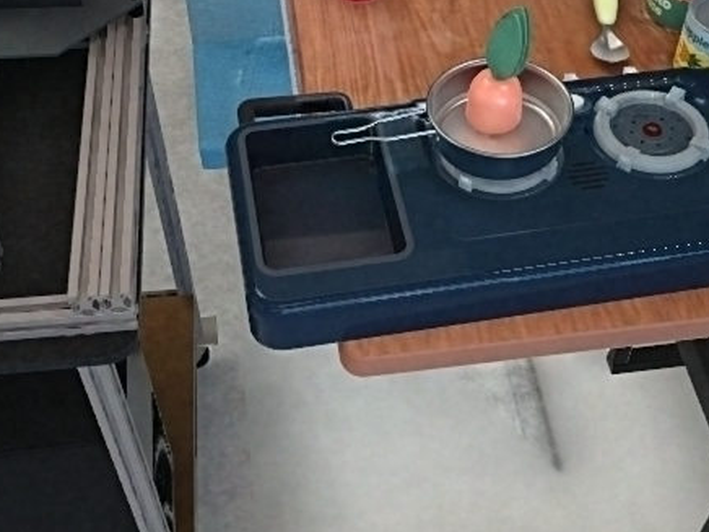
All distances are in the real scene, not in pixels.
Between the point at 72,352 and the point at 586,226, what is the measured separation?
0.35 meters

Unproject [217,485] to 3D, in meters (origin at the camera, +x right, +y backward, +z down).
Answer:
(-0.180, -1.391, 0.288)

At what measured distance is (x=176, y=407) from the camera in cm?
126.7

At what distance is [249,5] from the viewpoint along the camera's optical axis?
126.9 cm

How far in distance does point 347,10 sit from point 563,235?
329 millimetres

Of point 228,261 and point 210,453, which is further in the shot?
point 228,261

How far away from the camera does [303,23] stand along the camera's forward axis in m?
0.90

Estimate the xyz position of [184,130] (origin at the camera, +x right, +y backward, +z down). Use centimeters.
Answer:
(-28.9, -182.9, -22.9)

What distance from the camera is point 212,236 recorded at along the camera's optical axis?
65.87 inches

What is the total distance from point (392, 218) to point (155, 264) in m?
0.97

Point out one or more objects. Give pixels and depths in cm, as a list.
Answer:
- carrot (514, 39): 68.0 cm
- silver pot (480, 158): 69.0 cm

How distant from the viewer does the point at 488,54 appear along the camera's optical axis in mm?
705

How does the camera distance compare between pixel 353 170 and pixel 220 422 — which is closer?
pixel 353 170

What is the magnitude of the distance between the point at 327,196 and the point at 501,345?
16.9cm

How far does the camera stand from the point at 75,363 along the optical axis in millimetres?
700

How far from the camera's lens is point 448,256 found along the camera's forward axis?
2.221ft

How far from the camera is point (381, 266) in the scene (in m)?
0.67
